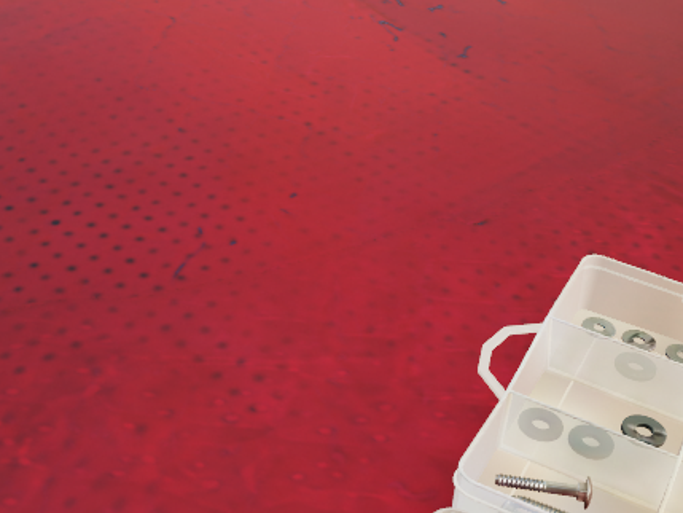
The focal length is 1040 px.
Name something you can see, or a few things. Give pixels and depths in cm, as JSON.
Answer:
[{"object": "carriage bolt", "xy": [583, 494], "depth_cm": 34.1}]

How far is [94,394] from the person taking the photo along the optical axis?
1.217 ft

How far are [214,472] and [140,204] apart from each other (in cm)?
17.4

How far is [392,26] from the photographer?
27.37 inches

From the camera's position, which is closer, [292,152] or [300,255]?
[300,255]

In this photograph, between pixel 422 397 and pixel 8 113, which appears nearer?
pixel 422 397

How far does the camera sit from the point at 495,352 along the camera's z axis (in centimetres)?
41.6

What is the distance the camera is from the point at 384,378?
1.298ft

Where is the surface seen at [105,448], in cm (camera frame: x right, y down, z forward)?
(-8.0, 6.5, 34.9)

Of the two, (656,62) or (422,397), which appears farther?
(656,62)

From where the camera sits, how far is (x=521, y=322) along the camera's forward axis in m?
0.435

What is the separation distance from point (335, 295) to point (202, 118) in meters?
0.164

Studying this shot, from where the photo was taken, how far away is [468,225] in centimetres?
49.7

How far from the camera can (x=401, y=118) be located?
58.6cm

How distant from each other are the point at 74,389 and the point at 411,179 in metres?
0.222

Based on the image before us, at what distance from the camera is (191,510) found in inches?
13.00

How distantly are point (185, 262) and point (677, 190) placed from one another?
0.873 ft

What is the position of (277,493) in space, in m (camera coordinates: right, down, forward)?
(-0.021, 0.078, 0.340)
